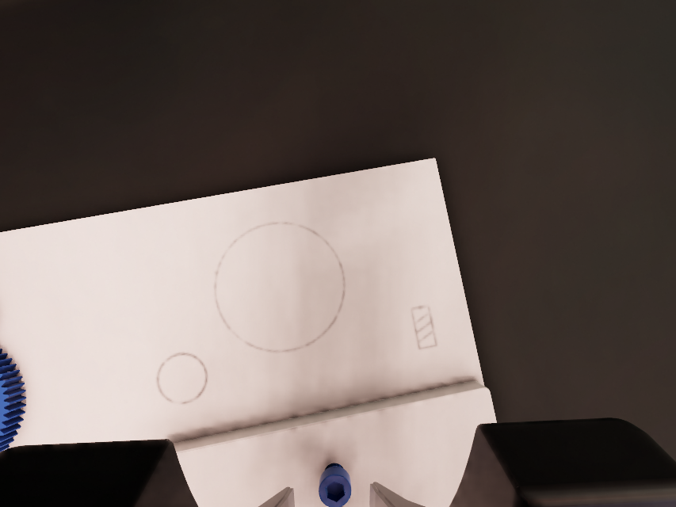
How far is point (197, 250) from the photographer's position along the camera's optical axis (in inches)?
7.64

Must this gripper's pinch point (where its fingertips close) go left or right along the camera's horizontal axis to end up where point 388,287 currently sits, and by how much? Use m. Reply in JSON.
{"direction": "right", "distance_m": 0.027}

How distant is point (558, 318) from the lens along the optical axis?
200 millimetres

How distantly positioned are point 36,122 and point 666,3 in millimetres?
345

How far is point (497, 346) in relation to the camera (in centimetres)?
19.8

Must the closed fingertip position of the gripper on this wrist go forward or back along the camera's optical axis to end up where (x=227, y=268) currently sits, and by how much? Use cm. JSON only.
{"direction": "forward", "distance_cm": 5.2}

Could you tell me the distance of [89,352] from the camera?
0.19 metres

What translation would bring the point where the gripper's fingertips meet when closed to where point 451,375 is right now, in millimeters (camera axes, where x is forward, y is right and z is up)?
(49, 57, 27)

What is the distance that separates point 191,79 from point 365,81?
0.09 meters

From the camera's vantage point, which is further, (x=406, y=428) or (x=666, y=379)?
(x=666, y=379)

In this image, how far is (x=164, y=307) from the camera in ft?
0.63

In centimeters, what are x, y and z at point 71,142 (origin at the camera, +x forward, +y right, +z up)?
(20.5, -13.5, 5.6)

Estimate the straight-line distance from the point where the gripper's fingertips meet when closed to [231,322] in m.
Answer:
0.09

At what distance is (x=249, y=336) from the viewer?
19.0cm

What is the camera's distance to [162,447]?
0.04 metres

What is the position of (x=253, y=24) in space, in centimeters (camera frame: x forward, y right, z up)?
(21.2, -4.5, 12.2)

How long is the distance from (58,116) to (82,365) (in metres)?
0.12

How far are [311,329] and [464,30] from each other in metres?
0.18

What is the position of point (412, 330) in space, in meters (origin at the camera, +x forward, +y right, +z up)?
(0.192, 0.036, -0.038)

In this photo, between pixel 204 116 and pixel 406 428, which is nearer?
pixel 406 428

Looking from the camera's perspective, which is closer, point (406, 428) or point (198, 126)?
point (406, 428)

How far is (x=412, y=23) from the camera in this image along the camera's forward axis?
214mm

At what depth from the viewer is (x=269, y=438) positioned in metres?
0.17

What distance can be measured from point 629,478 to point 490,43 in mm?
229

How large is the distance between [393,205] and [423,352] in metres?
0.07
